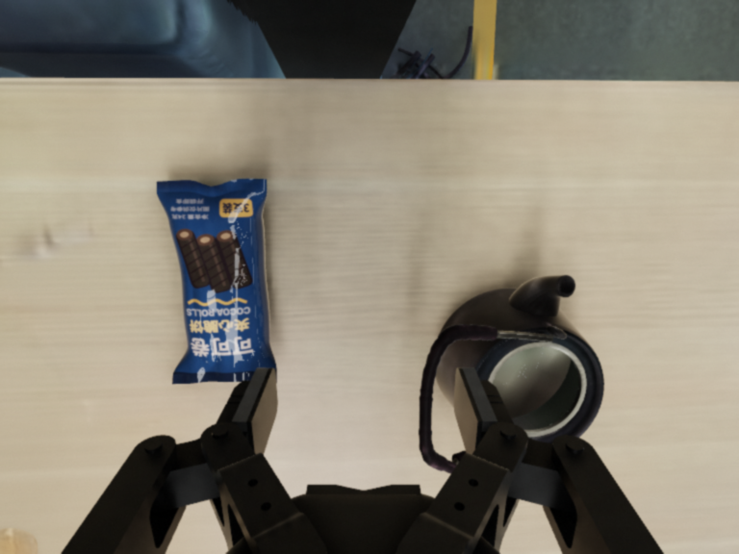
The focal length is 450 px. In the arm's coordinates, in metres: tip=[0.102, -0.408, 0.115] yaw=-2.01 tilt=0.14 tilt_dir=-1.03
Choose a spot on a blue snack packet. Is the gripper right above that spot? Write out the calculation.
Blue snack packet: at (237, 326)
Going straight down, the gripper lands at: (354, 311)
Error right in the image ~ -0.068 m
Error up in the image ~ 0.001 m
Image right, in the arm's axes = (cos(yaw), sin(yaw)) = (cos(-2.01), sin(-2.01)) = (-0.425, -0.905)
Image up, in the arm's axes = (-sin(yaw), cos(yaw)) = (0.905, -0.425)
Move = error right * image right + error up * image up = -0.068 * (-0.425, -0.905) + 0.001 * (0.905, -0.425) = (0.030, 0.061) m
Goal = tip + move = (0.102, -0.408) + (0.030, 0.061) = (0.132, -0.347) m
Length of the move = sqrt(0.030**2 + 0.061**2) = 0.068 m
Lined up (within 0.02 m)? 0.068 >= 0.02, so no
